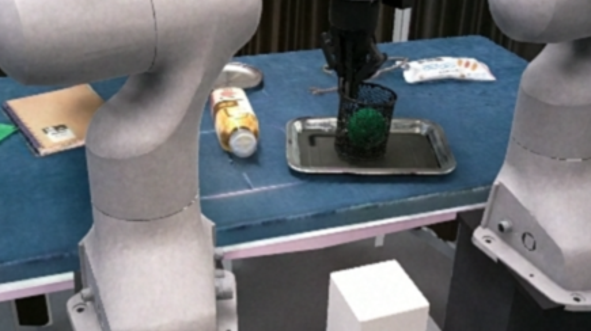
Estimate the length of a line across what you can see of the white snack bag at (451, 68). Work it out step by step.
Actual size ≈ 17.0 cm
Edge pixels: (406, 70), (488, 68)
Size in pixels = √((488 - 406)² + (70 - 68)²) = 82 px
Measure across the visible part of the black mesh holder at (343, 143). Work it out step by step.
Actual size ≈ 8.2 cm
Edge pixels: (337, 118), (391, 124)
Size in pixels = √((391 - 337)² + (124 - 118)²) = 54 px
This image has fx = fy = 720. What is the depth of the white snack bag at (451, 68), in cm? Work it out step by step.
Depth = focal length × actual size / size in pixels = 720 × 17.0 / 82 = 149.3 cm
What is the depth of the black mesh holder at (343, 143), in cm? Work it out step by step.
Depth = focal length × actual size / size in pixels = 720 × 8.2 / 54 = 109.3 cm
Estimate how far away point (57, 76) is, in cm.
60.7
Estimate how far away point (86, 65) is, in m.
0.608
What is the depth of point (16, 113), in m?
1.199
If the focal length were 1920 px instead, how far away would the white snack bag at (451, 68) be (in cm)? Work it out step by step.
Depth = focal length × actual size / size in pixels = 1920 × 17.0 / 82 = 398.0 cm
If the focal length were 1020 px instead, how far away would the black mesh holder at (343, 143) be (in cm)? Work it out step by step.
Depth = focal length × actual size / size in pixels = 1020 × 8.2 / 54 = 154.9 cm
